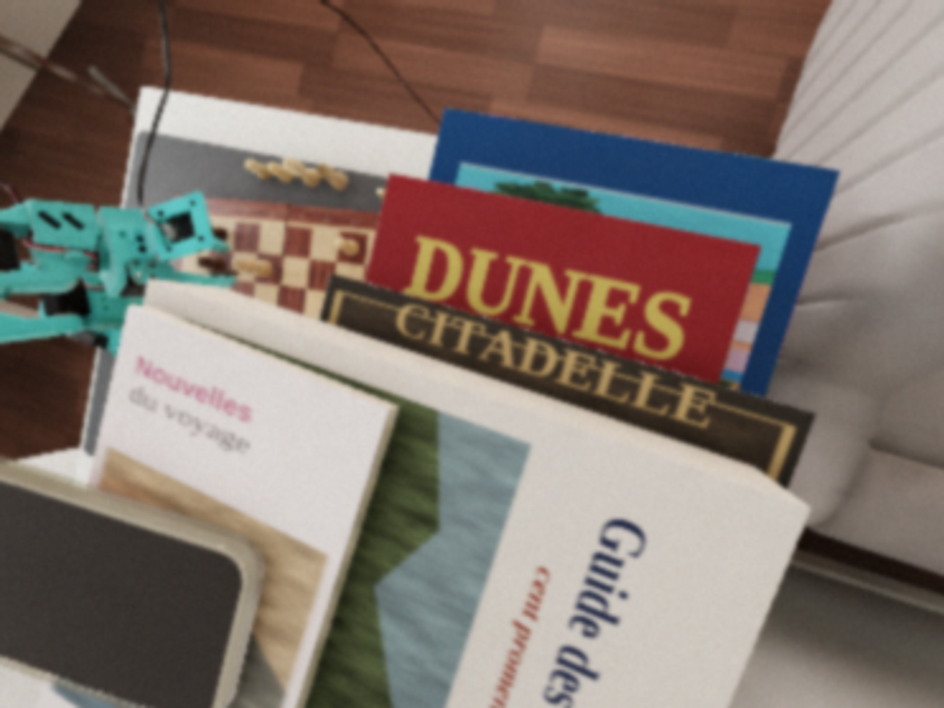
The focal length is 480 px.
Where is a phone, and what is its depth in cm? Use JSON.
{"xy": [64, 546], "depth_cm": 16.1}
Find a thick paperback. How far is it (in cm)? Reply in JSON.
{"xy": [601, 609], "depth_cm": 14.7}
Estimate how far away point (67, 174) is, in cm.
153.9
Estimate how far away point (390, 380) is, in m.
0.161
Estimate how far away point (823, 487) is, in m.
0.519
